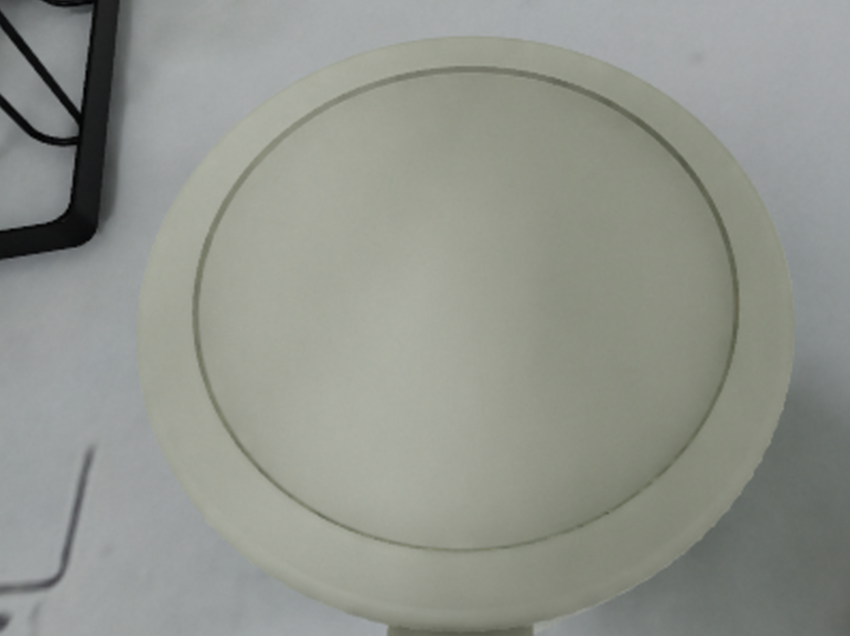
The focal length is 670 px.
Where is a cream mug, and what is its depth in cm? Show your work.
Position in the image: (547, 321)
Opposite edges: (137, 351), (642, 582)
Apparent span = sqrt((642 - 137)^2 + (582 - 351)^2) = 555 px
True span ≈ 6.1 cm
Distance from the camera = focal length * true span / apparent span = 670 * 6.1 / 555 = 7.4 cm
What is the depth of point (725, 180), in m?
0.089
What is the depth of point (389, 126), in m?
0.095
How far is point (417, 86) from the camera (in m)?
0.098
